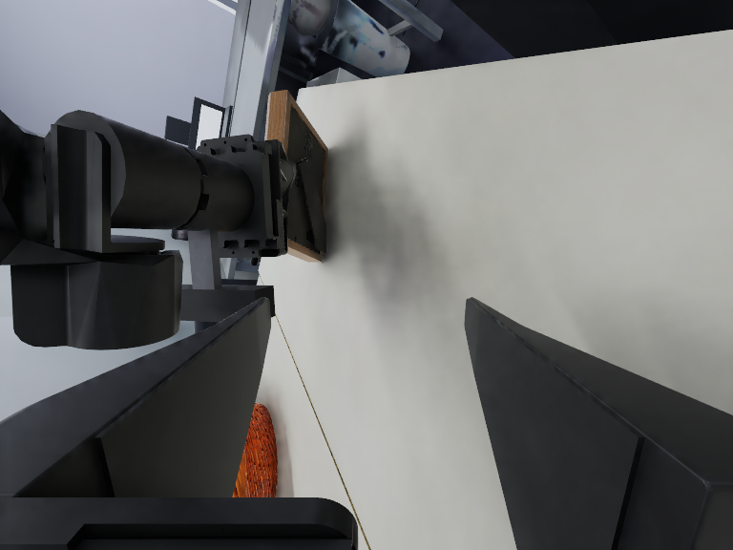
### Does the surface at (134, 195) or the surface at (531, 199) sit farther from the camera?
The surface at (531, 199).

### What distance separates the surface at (544, 71) from the camera?
0.183 meters.

### Does the surface at (1, 316) appear deeper in the image than the surface at (526, 243)?
Yes.

### Camera-to-surface at (554, 166) range?
0.172 meters.

### Could you estimate how far the surface at (456, 251) is from the camera?
0.225 meters.

### What's the distance between the surface at (526, 243) and the surface at (456, 251)?
0.052 meters.

